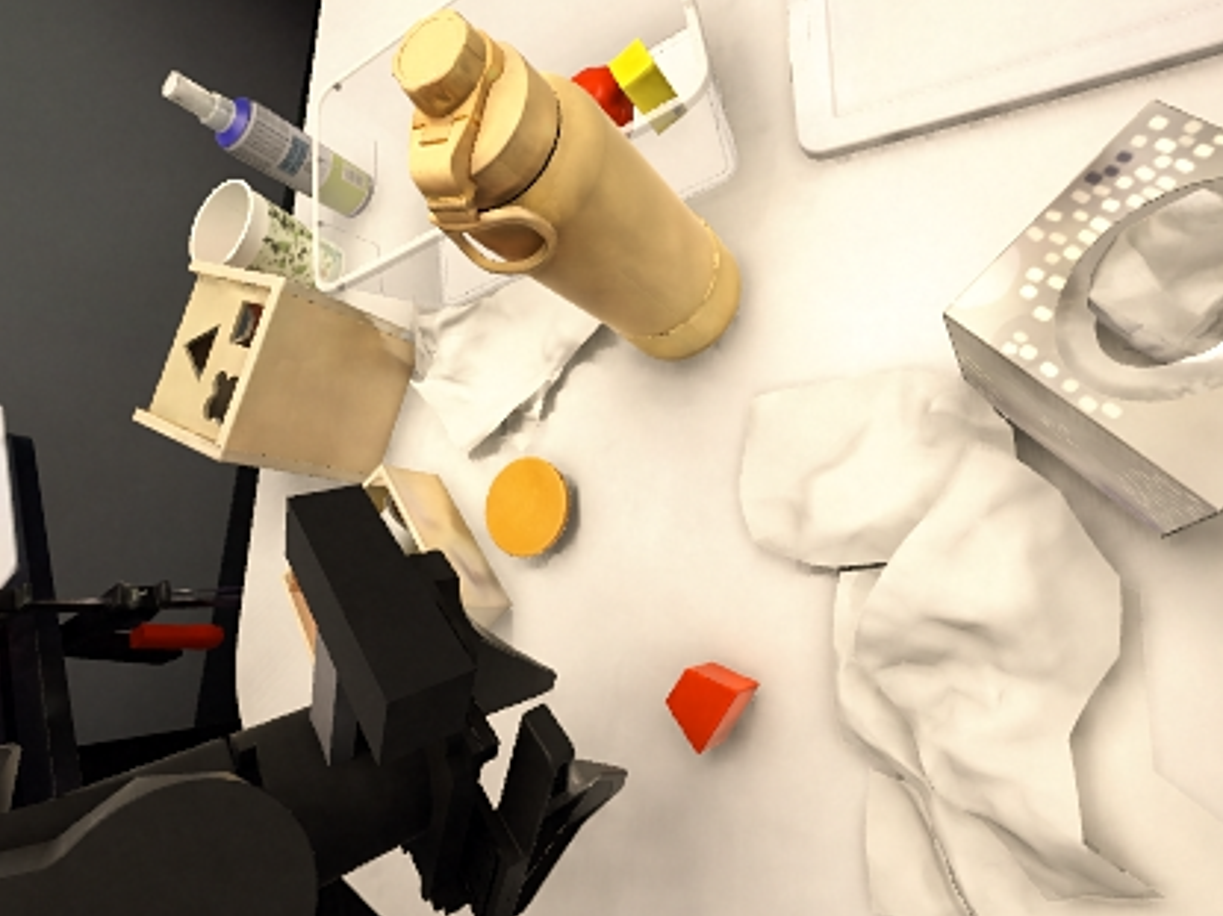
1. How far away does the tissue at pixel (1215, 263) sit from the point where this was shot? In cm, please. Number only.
22.5
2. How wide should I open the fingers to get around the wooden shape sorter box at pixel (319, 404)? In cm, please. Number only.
18.9
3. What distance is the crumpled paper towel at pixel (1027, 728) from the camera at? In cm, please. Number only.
31.2
